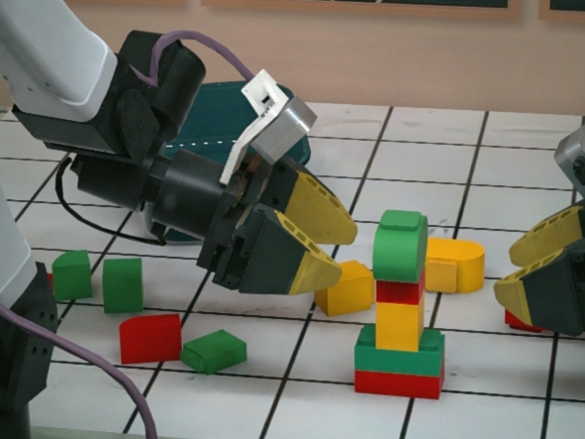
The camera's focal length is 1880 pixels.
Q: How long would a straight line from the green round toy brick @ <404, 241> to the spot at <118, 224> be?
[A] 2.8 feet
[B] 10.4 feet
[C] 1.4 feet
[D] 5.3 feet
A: [C]
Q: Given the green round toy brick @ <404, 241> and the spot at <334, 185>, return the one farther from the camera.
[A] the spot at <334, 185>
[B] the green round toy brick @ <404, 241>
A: [A]
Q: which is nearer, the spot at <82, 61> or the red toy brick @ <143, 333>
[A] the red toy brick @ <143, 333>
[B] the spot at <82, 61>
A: [B]
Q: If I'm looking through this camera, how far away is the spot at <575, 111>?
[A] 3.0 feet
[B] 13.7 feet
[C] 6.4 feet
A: [C]
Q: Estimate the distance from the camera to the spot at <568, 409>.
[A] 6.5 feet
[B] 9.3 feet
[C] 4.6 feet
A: [C]
